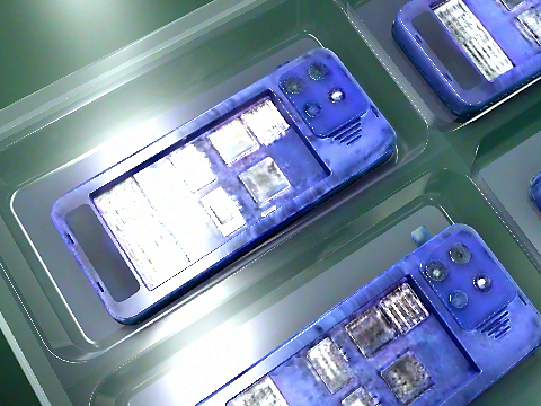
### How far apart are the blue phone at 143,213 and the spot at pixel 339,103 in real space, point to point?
About 3.4 in apart.

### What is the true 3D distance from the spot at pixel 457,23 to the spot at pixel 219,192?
My estimate is 5.0 in.

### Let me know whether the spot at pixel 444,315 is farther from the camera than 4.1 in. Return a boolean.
true

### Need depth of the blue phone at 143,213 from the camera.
Depth: 9.5 in.

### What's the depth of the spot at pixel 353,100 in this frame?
Approximately 9.8 in.

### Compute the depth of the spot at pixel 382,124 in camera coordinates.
It's roughly 9.8 in from the lens.

